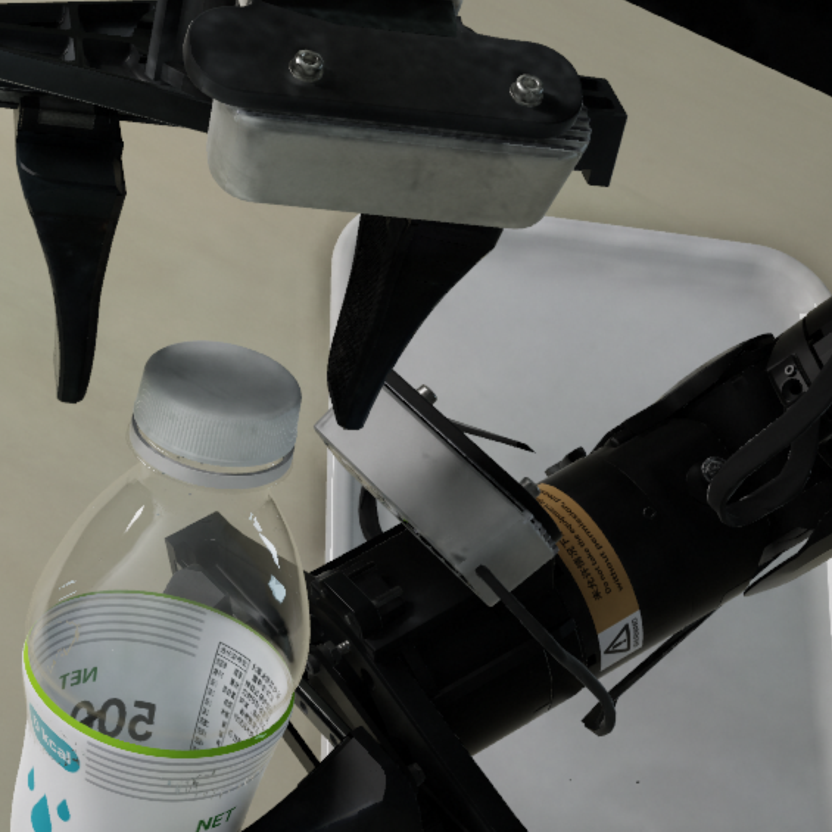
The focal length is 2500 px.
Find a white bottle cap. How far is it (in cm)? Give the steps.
Pixel: (189, 382)
Edges: (140, 384), (297, 423)
Apparent span = sqrt((297 - 140)^2 + (423 - 384)^2) = 162 px
Physical span ≈ 3.9 cm
Distance from the camera = focal length * physical span / apparent span = 2500 * 3.9 / 162 = 60.2 cm
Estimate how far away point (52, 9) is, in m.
0.580
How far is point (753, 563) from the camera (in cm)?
71.4
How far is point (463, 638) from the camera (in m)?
0.675
